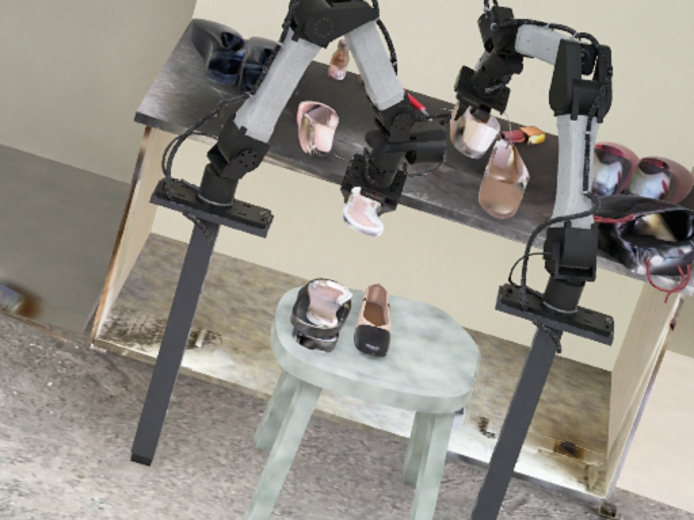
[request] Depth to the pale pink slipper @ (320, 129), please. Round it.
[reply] 15 ft
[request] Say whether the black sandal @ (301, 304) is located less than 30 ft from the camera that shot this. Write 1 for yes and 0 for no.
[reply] 1
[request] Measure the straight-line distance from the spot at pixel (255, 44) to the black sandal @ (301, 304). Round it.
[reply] 3 ft
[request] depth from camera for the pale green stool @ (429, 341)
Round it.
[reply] 15 ft
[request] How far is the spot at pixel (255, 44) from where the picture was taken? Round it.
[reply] 16 ft
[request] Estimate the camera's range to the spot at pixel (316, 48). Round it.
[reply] 14 ft
